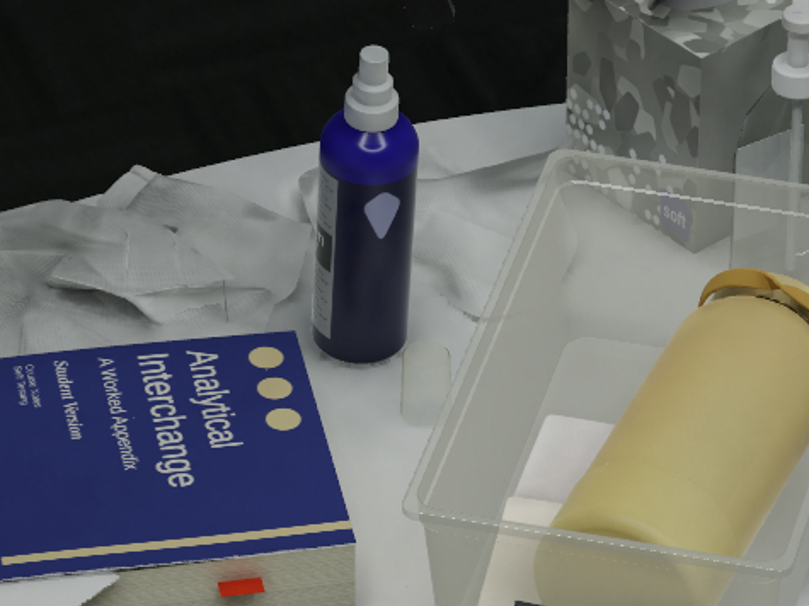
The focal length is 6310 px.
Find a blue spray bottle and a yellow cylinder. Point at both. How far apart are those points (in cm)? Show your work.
Blue spray bottle: pixel (380, 150), depth ≈ 326.3 cm
Yellow cylinder: pixel (755, 431), depth ≈ 317.7 cm
Offset across the image ≈ 24.0 cm
Depth offset = 326.3 − 317.7 = 8.6 cm
Total distance = √(offset across the image² + depth offset²) = √(24.0² + 8.6²) = 25.5 cm
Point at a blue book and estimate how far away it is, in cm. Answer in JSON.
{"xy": [213, 424], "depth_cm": 322.9}
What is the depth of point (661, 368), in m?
3.21
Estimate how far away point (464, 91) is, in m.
4.83
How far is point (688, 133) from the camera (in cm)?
339.0
